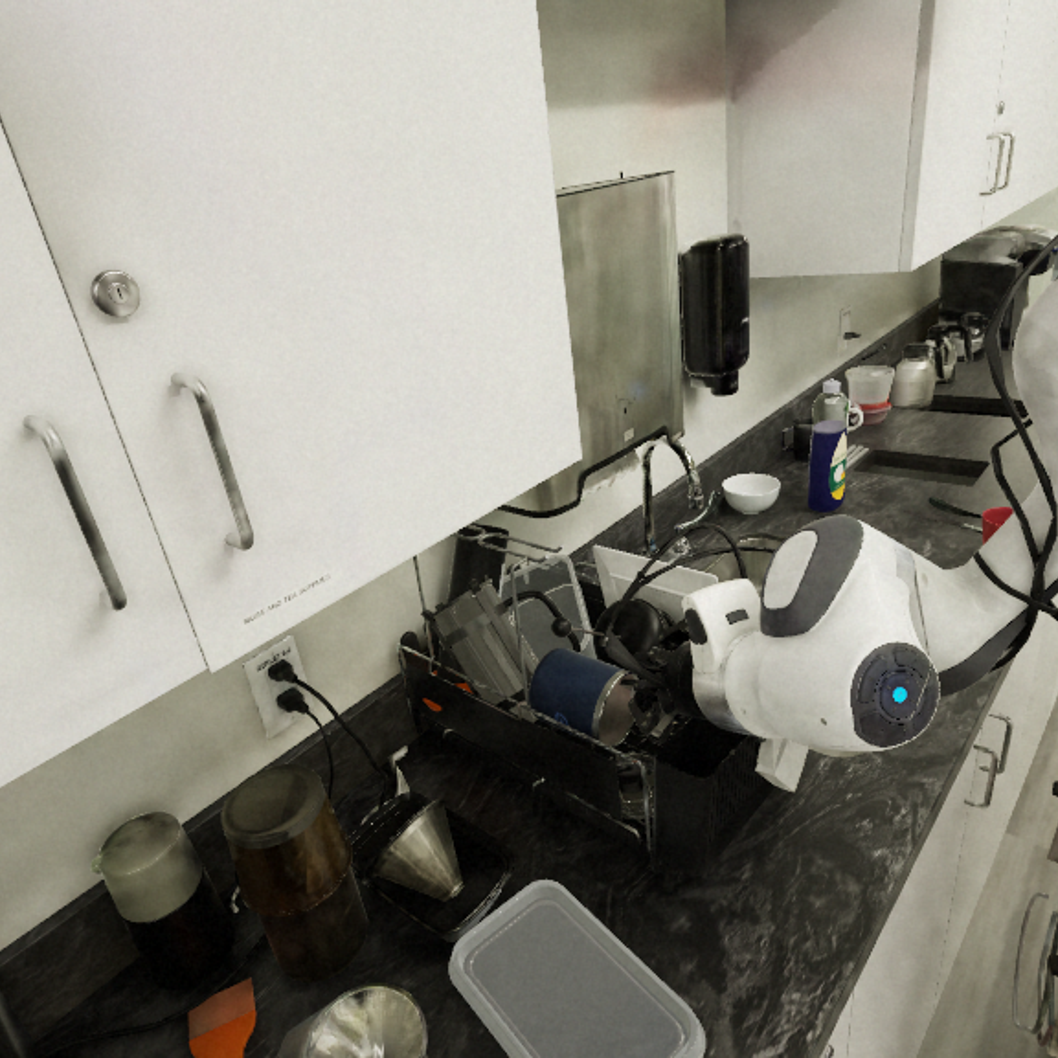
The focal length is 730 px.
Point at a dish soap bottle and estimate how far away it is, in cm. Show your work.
Position in the image: (829, 430)
Edges: (825, 512), (829, 393)
Size in pixels = sqrt((829 - 825)^2 + (512 - 393)^2) = 119 px
True size: about 24.1 cm
Depth = focal length * true size / size in pixels = 730 * 24.1 / 119 = 147.8 cm
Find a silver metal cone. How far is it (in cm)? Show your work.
Position in the image: (427, 867)
Edges: (399, 830), (460, 890)
Size in pixels = sqrt((460 - 399)^2 + (890 - 830)^2) = 86 px
True size: about 9.7 cm
Depth = focal length * true size / size in pixels = 730 * 9.7 / 86 = 82.3 cm
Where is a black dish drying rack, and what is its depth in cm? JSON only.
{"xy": [561, 761], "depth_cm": 81.9}
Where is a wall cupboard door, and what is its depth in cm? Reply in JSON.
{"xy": [976, 46], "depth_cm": 127.8}
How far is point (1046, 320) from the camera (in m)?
0.46
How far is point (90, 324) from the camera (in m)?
0.38
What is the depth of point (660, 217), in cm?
93.6
